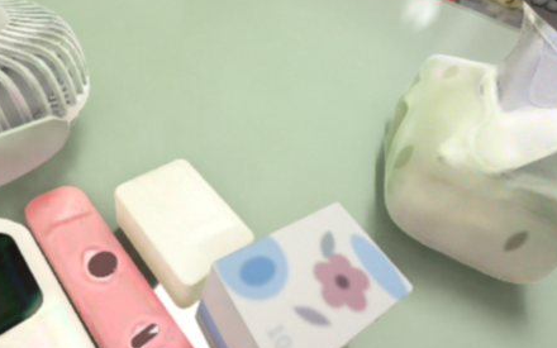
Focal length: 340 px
Depth estimate for the cream-white rectangular block at (x=181, y=249), please.
Answer:
142 millimetres
How much farther from the viewer is the pink remote at (x=81, y=266) than the white flower-patterned box at (x=280, y=315)?
Answer:
33 millimetres
From where the camera sits, does the spot at (x=210, y=281) lie nearer than the spot at (x=404, y=161)? True or false?
Answer:
true
What is the depth value of the spot at (x=242, y=308)?
Answer:
108 millimetres
Distance of the spot at (x=362, y=233) from the lens?
Answer:
143 millimetres
Find the distance between the spot at (x=109, y=239) and the camera.
Answer:
155 millimetres
